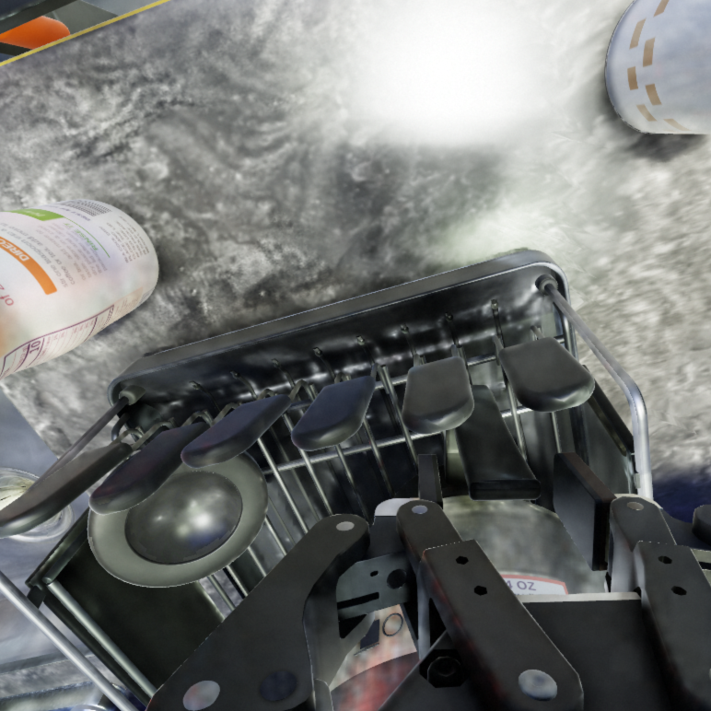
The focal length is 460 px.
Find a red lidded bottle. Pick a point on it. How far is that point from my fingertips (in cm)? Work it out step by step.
Where the fingertips would meet: at (494, 478), depth ≈ 16.6 cm
Red lidded bottle: at (47, 254), depth ≈ 21.4 cm
Forward = object depth - fingertip depth = 21.4 - 16.6 = 4.8 cm
Right of the fingertips ≈ -19.9 cm
Down from the fingertips ≈ -9.2 cm
Distance = √(forward² + right² + down²) = √(4.8² + (-19.9)² + (-9.2)²) = 22.4 cm
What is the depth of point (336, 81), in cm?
25.8
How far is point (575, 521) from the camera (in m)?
0.14
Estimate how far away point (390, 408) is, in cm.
33.7
